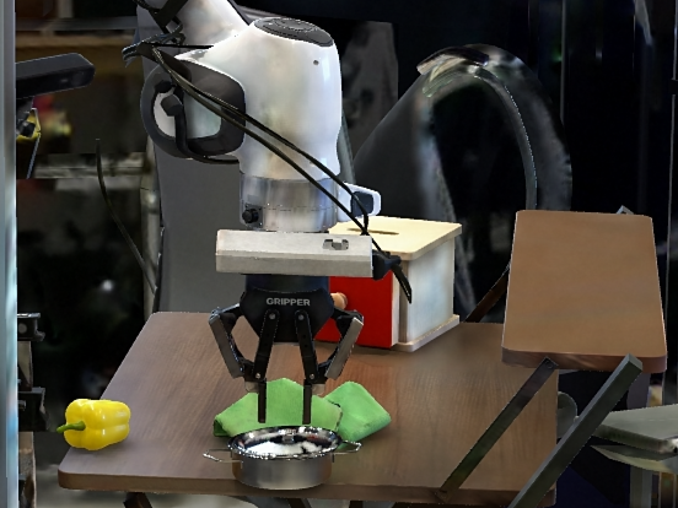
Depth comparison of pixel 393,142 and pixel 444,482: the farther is pixel 393,142.
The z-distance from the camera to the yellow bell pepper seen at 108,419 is 8.9 feet.
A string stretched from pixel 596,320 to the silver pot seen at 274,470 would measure 1.1 feet.
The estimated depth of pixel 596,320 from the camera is 8.9 feet.
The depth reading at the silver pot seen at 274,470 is 8.5 feet.
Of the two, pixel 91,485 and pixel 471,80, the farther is pixel 471,80.
